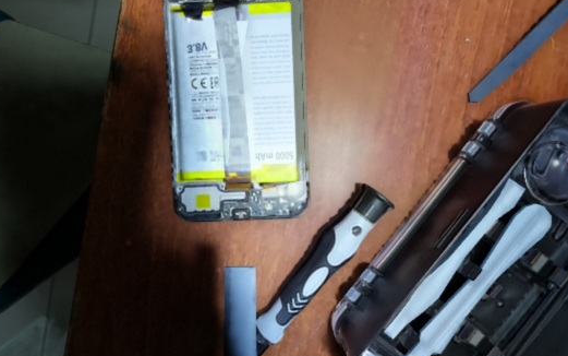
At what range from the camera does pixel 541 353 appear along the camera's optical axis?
0.557 feet

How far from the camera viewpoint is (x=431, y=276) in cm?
14.9

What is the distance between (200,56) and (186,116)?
32mm

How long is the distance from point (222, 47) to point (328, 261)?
0.121m

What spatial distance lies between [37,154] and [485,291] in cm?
46.9

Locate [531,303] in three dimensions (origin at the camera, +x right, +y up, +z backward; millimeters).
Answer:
(117, -59, -168)

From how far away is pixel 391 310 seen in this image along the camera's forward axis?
0.146 metres

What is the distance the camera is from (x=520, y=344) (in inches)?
5.99

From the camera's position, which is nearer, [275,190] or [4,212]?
[275,190]

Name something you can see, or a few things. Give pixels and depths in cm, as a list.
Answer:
- pry tools (440, 323): 15.3 cm
- clear suction cup (556, 158): 15.4 cm

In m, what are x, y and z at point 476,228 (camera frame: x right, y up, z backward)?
(0.082, -0.022, -0.149)

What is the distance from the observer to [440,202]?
6.73 inches

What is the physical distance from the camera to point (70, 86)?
15.47 inches

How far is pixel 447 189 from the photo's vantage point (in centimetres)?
17.2

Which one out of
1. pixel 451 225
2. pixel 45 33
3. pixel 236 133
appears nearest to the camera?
pixel 451 225

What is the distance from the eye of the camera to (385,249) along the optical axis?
0.180m

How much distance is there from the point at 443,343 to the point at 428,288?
0.027 m

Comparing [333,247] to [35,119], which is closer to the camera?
[333,247]
